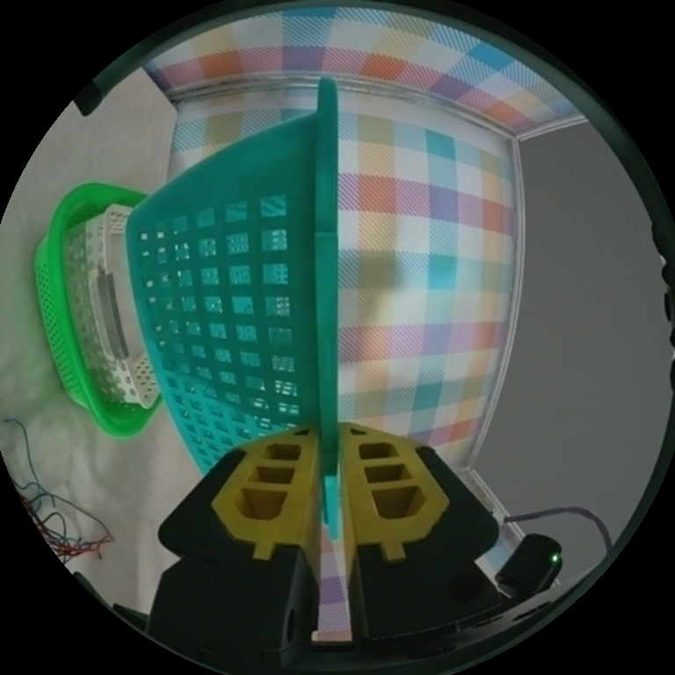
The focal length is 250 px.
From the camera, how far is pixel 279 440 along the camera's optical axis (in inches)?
2.74

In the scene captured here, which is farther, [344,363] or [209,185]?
[344,363]

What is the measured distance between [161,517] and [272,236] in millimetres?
537

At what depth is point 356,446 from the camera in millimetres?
66

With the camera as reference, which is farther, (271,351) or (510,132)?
(510,132)

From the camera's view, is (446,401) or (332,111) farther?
(446,401)

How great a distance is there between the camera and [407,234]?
1.683 ft

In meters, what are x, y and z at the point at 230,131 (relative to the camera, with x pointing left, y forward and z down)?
(0.235, 0.369, -0.454)

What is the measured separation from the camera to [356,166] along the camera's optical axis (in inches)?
17.58

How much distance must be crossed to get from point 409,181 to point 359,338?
395 mm

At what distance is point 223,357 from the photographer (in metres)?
0.21

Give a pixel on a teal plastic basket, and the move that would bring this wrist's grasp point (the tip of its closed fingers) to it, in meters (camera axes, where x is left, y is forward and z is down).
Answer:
[286, 185], offset (0.012, -0.031, -0.081)

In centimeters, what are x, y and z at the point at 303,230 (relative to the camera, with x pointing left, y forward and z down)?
(1.0, 6.5, -3.1)

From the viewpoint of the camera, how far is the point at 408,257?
0.53m

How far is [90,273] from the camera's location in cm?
13.9

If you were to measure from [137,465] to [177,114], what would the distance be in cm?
74.0

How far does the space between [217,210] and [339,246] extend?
0.46 m

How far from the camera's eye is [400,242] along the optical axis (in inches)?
20.34
